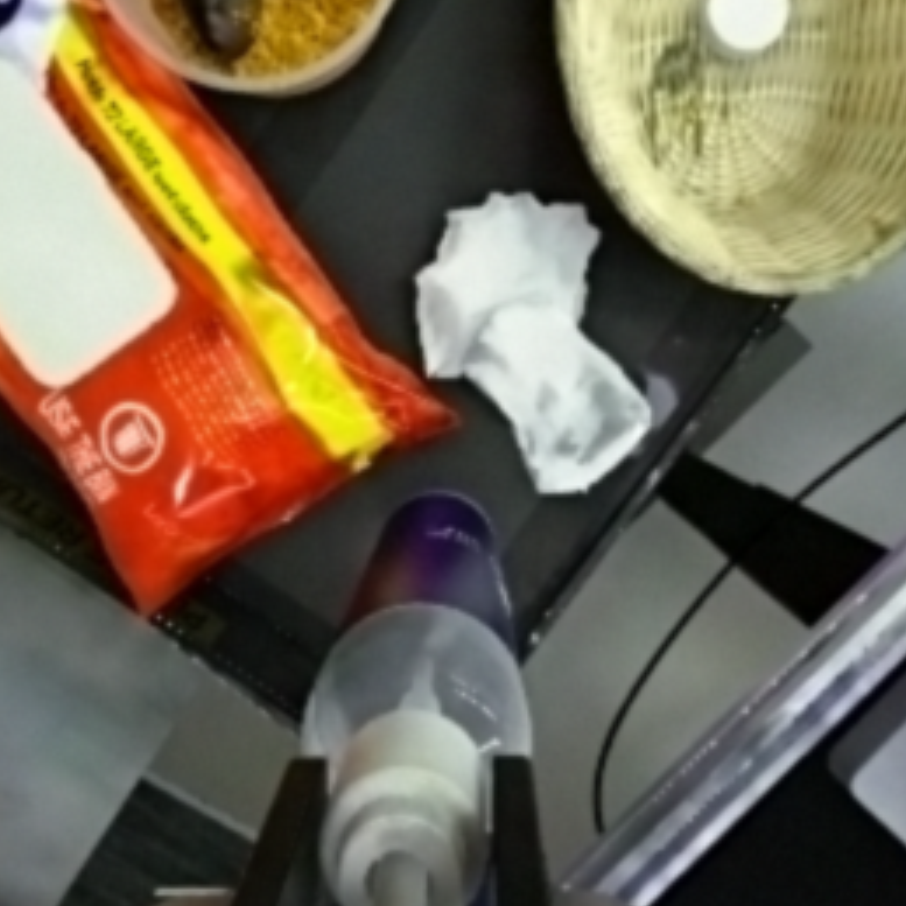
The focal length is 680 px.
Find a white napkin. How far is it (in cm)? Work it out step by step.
Pixel: (519, 355)
Opposite edges: (484, 207), (568, 492)
Span in pixels = √((568 − 484)² + (492 − 207)²) = 297 px
True span ≈ 12.6 cm
Distance from the camera = focal length × true span ÷ span in pixels = 680 × 12.6 ÷ 297 = 28.8 cm
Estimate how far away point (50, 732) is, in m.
0.33
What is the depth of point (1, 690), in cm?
33.0
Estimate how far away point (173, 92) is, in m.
0.25
